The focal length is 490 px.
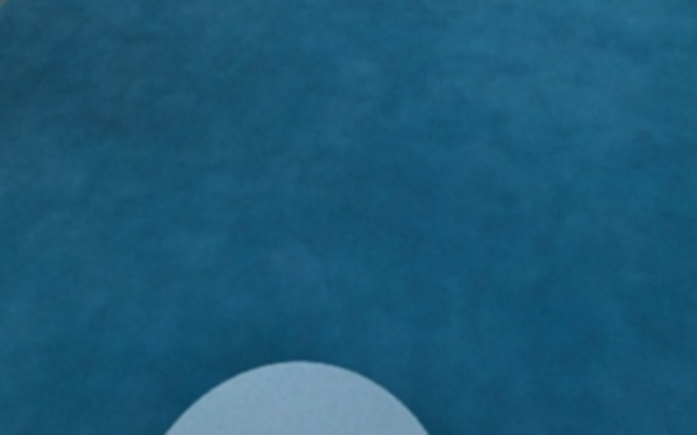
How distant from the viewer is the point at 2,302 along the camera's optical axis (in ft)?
0.587

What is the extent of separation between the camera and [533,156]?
21.5 cm

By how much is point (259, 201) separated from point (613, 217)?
0.141 m

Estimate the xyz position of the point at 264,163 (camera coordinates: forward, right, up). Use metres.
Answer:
(0.214, -0.037, 0.023)

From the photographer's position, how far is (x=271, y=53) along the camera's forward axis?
0.824ft

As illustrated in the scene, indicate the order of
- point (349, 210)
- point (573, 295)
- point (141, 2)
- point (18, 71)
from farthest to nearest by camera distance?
point (141, 2), point (18, 71), point (349, 210), point (573, 295)

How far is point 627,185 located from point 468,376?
0.107 metres

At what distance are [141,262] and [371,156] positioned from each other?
104 millimetres

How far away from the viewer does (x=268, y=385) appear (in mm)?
94

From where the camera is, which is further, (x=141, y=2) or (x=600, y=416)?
(x=141, y=2)

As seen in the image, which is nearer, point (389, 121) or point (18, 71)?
point (389, 121)

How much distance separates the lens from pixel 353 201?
0.203m

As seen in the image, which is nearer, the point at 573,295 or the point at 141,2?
the point at 573,295

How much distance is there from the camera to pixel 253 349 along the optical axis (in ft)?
0.555

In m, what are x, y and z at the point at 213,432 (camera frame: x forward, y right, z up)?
(0.089, -0.025, -0.040)

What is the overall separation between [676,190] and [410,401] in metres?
0.140

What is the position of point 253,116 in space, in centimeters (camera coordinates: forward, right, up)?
(22.8, -4.4, 4.6)

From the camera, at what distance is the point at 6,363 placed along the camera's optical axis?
166 millimetres

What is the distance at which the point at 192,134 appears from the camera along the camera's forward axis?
223 millimetres

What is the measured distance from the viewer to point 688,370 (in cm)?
16.6

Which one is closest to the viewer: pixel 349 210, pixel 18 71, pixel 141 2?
pixel 349 210

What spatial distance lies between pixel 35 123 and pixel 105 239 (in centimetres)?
7.9

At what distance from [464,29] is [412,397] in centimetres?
18.7
